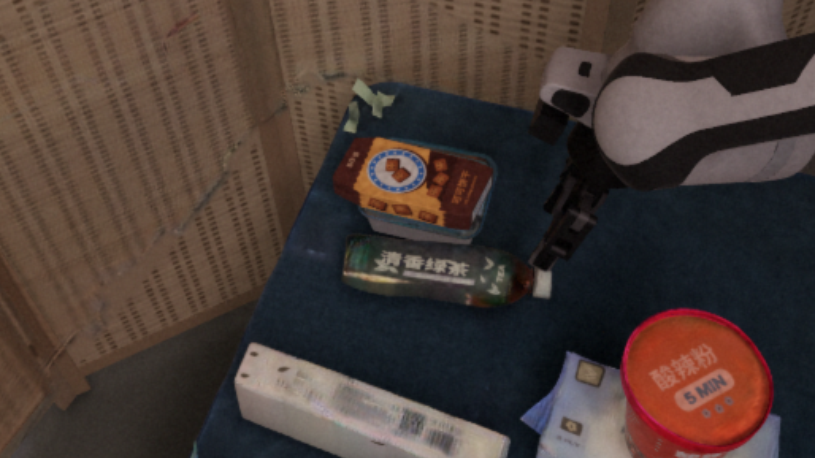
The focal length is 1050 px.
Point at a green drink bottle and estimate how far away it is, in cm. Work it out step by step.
Pixel: (416, 263)
Edges: (344, 259), (534, 283)
Size in pixels = sqrt((534 - 344)^2 + (283 - 259)^2) = 192 px
Physical size: about 20.3 cm
Distance from the camera = focal length * physical size / size in pixels = 1050 * 20.3 / 192 = 111.0 cm
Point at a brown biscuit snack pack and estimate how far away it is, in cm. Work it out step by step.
Pixel: (452, 202)
Edges: (339, 164), (485, 200)
Size in pixels = sqrt((485 - 339)^2 + (200 - 164)^2) = 150 px
Physical size: about 16.5 cm
Distance from the camera = focal length * physical size / size in pixels = 1050 * 16.5 / 150 = 115.5 cm
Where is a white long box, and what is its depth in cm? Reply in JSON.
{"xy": [368, 431], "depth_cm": 97.9}
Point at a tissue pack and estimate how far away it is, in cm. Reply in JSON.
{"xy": [574, 430], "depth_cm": 95.1}
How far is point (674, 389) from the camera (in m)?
0.850
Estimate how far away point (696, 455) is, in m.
0.845
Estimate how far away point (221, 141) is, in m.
1.660
